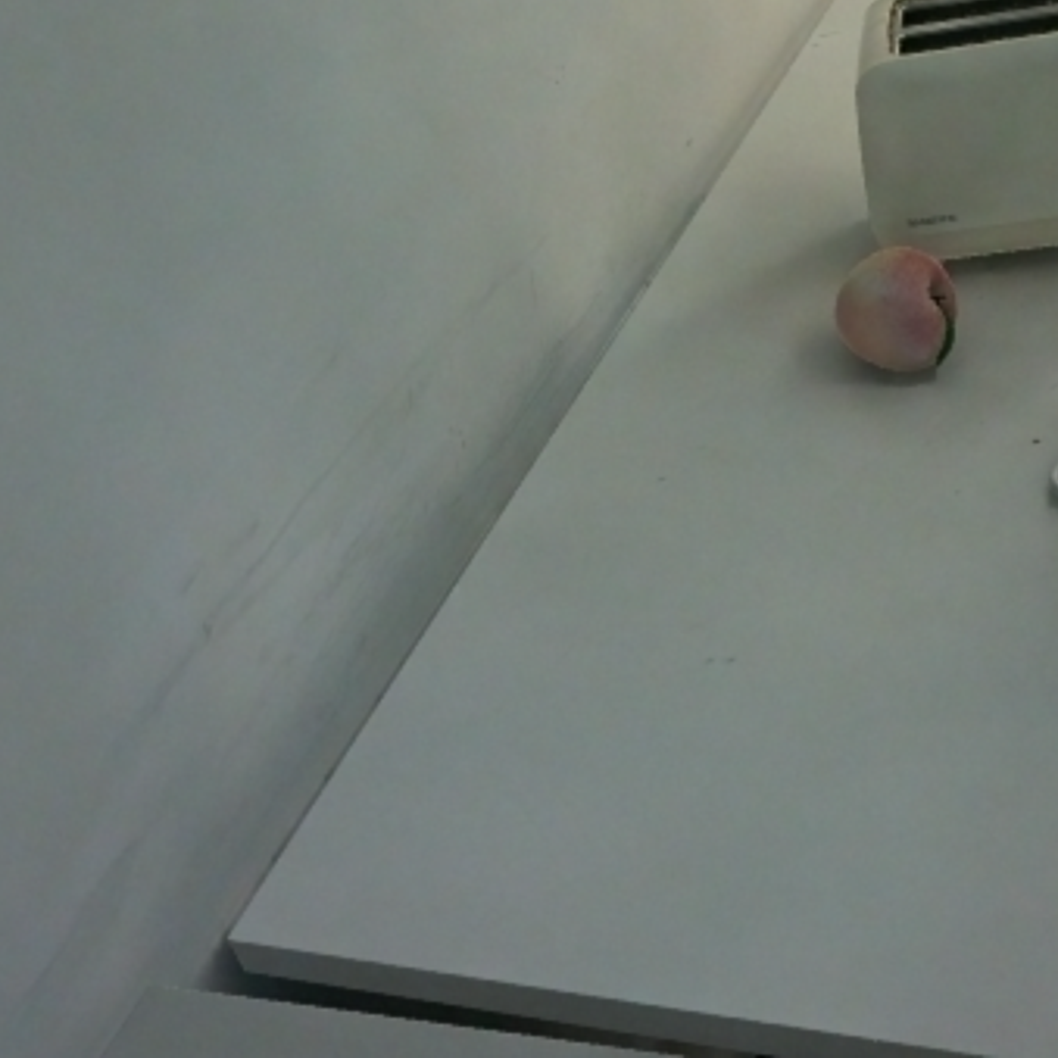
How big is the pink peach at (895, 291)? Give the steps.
True size ~ 7.8 cm
Endpoints: (895, 246), (895, 370)
Apparent size = 370 - 246 = 124 px
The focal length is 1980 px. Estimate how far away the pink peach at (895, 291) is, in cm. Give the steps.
Depth = focal length * true size / apparent size = 1980 * 7.8 / 124 = 124.5 cm
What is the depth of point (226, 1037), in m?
0.917
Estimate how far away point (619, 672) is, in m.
1.087
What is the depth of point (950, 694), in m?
1.020
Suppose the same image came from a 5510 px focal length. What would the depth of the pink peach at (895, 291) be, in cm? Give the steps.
Depth = focal length * true size / apparent size = 5510 * 7.8 / 124 = 346.6 cm
